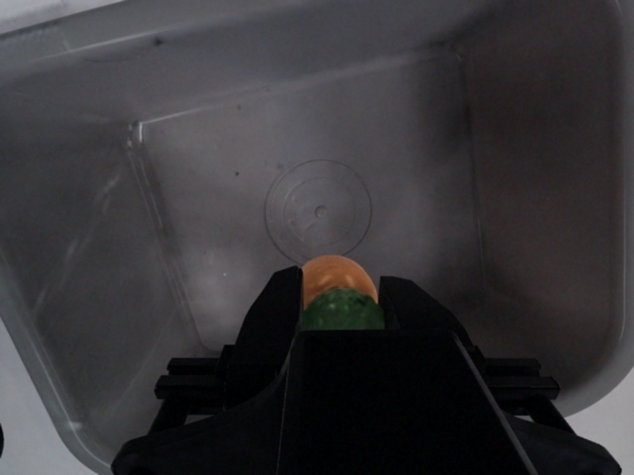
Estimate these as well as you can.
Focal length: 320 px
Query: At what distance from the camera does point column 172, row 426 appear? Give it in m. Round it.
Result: Approximately 0.07 m
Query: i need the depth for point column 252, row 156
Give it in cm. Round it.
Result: Approximately 17 cm
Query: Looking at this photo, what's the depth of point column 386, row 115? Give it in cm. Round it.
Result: Approximately 17 cm
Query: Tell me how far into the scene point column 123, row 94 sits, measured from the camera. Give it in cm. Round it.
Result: Approximately 14 cm
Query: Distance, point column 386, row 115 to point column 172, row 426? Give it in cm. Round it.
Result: Approximately 16 cm
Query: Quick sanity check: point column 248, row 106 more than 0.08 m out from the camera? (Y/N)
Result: Y
